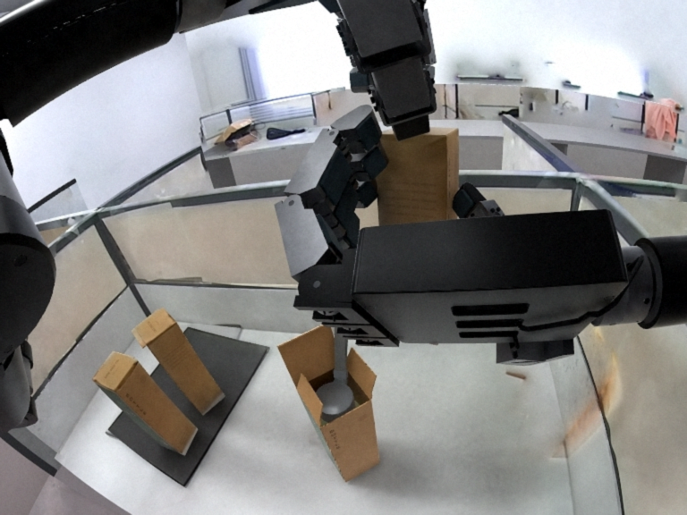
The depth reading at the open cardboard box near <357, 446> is 366 mm.
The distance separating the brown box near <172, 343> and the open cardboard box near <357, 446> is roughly 322 mm.
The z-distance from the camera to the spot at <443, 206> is 253 mm.
